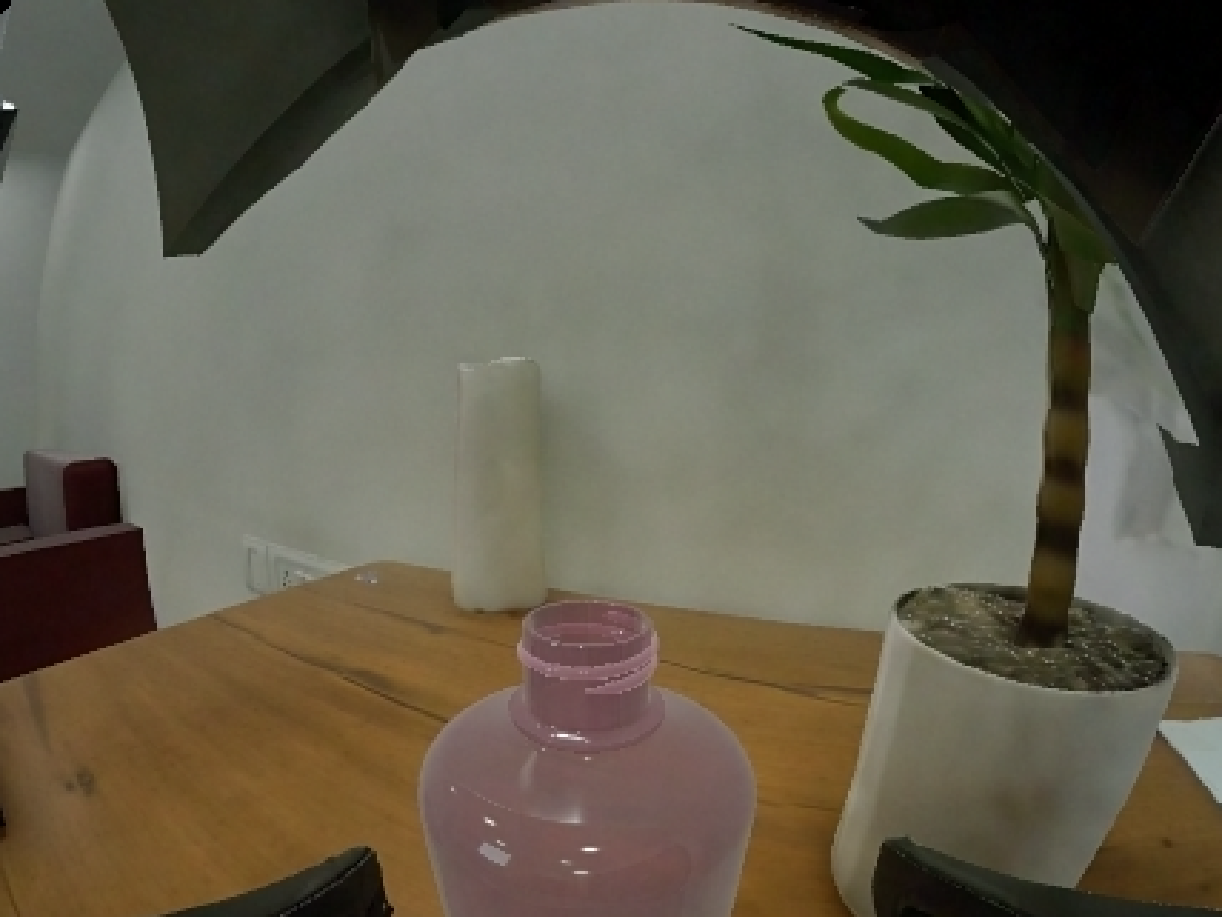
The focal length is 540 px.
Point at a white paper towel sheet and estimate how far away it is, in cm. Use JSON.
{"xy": [1172, 729], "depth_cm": 18.6}
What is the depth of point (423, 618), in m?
0.422
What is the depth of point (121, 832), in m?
0.135
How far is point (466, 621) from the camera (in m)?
0.422
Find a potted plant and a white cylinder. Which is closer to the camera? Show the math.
Potted plant: at (986, 718), depth ≈ 10.6 cm
White cylinder: at (506, 584), depth ≈ 43.8 cm
Depths: 10.6 < 43.8
Closer to the camera: potted plant
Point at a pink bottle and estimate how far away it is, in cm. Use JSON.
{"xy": [581, 818], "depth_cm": 7.1}
